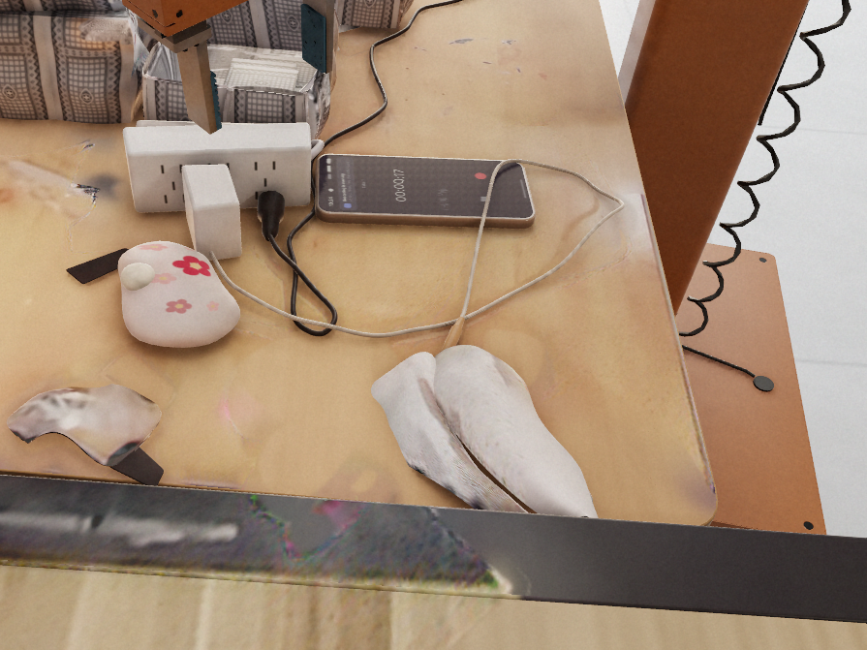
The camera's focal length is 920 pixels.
[request] Can I get the width of the white floral pouch? (Unit: millimetres)
[reply] Best guess: 65mm.
[request] Could you estimate how far the crumpled plastic wrapper is from the camera? (Unit: millimetres)
[reply] 524mm or so.
